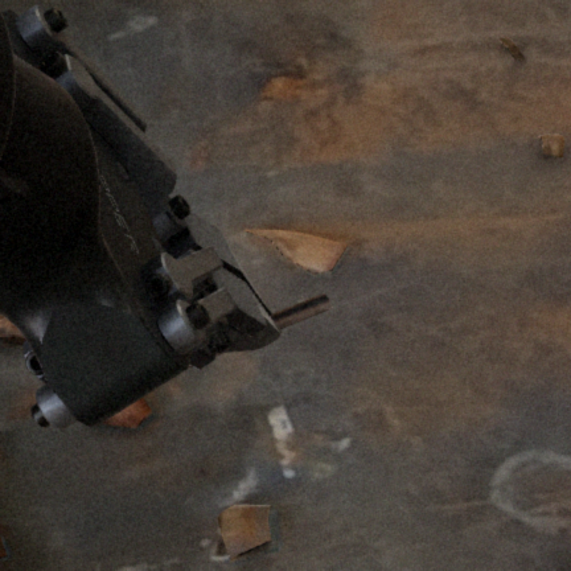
> How far should the jaws open to grab the wood chip located at 241,532? [cm]
1.2 cm
> Determine the distance from the wood chip located at 241,532 to the pointed wood chip located at 317,261. [cm]
10.3 cm
> Need depth of the thin brown rod from the camera. [cm]
62.5 cm
